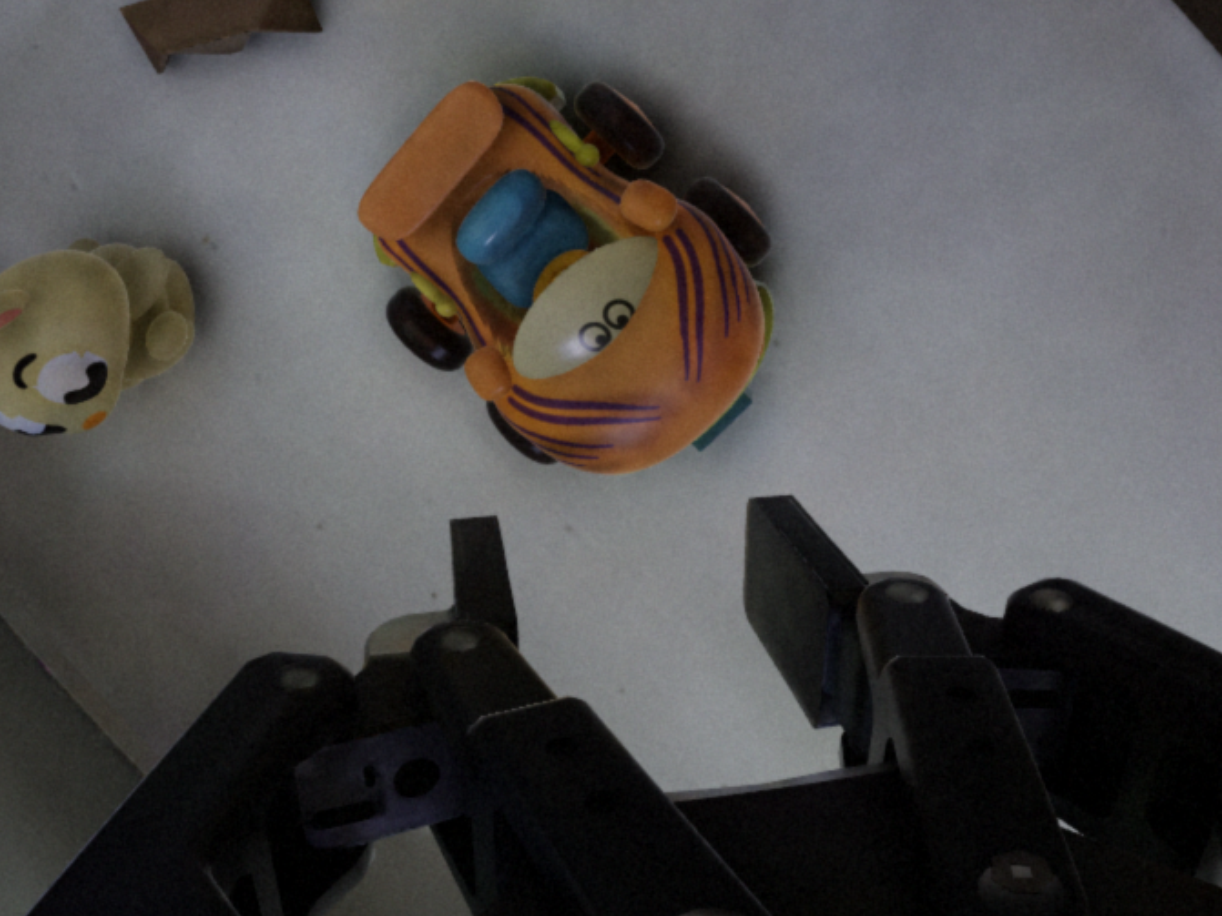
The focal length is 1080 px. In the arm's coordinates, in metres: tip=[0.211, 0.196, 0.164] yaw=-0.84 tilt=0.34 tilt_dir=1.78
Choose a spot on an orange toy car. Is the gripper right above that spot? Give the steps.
Orange toy car: pixel (529, 270)
Spot straight below the gripper: (667, 436)
Error right in the picture: about -0.037 m
Error up in the picture: about 0.046 m
Picture right, in the arm's axes = (cos(yaw), sin(yaw)) = (cos(-0.84), sin(-0.84)) = (0.667, -0.745)
Picture up, in the arm's axes = (-sin(yaw), cos(yaw)) = (0.745, 0.667)
Move = error right * picture right + error up * picture up = -0.037 * (0.667, -0.745) + 0.046 * (0.745, 0.667) = (0.010, 0.058) m
Goal = tip + move = (0.211, 0.196) + (0.010, 0.058) = (0.221, 0.254) m
Length of the move = sqrt(0.010^2 + 0.058^2) = 0.059 m
Lined up (within 0.02 m)? 0.059 >= 0.02, so no
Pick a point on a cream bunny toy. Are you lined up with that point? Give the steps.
Cream bunny toy: pixel (70, 365)
Spot straight below the gripper: (667, 436)
Error right in the picture: about -0.157 m
Error up in the picture: about 0.030 m
Picture right, in the arm's axes = (cos(yaw), sin(yaw)) = (cos(-0.84), sin(-0.84)) = (0.667, -0.745)
Picture up, in the arm's axes = (-sin(yaw), cos(yaw)) = (0.745, 0.667)
Move = error right * picture right + error up * picture up = -0.157 * (0.667, -0.745) + 0.030 * (0.745, 0.667) = (-0.082, 0.137) m
Goal = tip + move = (0.211, 0.196) + (-0.082, 0.137) = (0.129, 0.333) m
Length of the move = sqrt((-0.082)^2 + 0.137^2) = 0.160 m
Lined up (within 0.02 m)? 0.160 >= 0.02, so no
